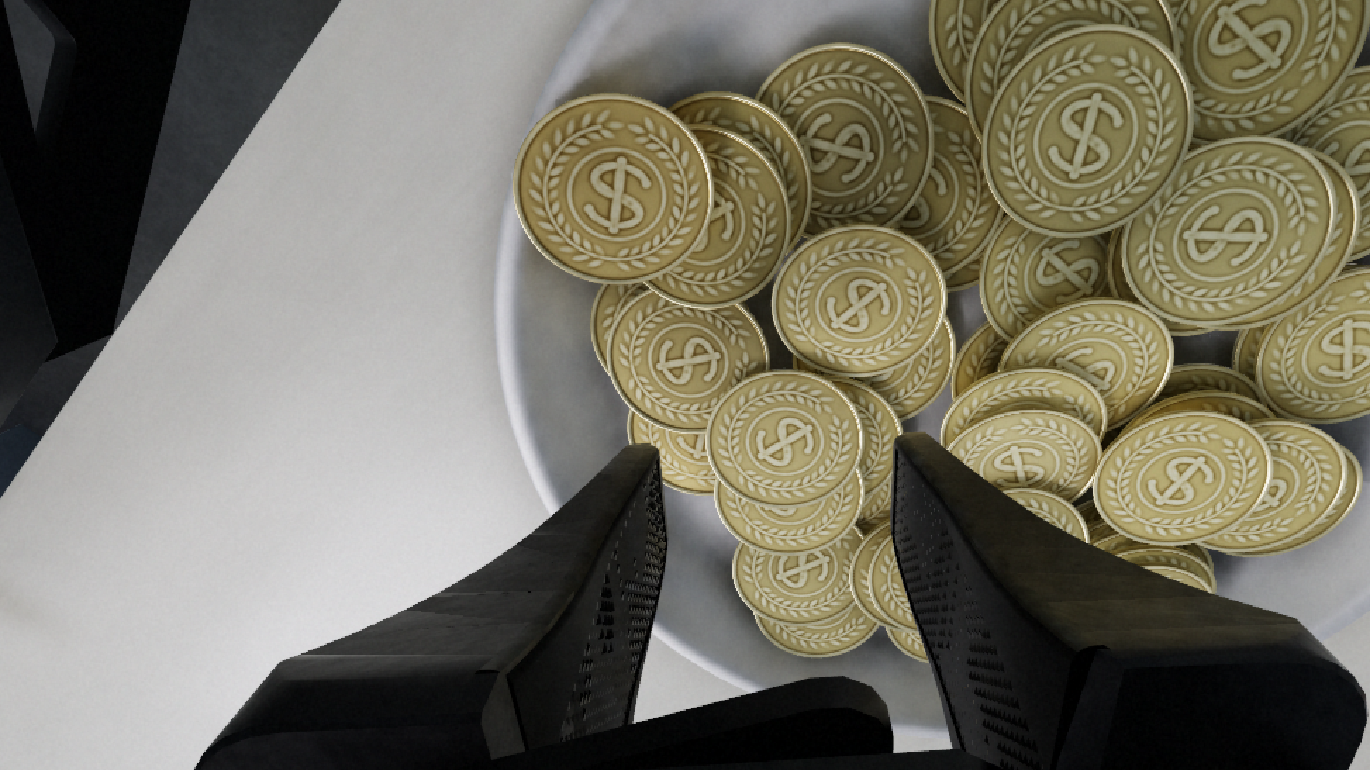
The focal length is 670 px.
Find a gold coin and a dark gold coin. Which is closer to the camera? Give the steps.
Gold coin: pixel (769, 434), depth ~ 14.3 cm
Dark gold coin: pixel (882, 127), depth ~ 11.7 cm
Compare the depths: 11.7 < 14.3
Closer to the camera: dark gold coin
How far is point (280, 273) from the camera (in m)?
0.143
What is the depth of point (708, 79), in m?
0.120
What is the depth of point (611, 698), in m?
0.088
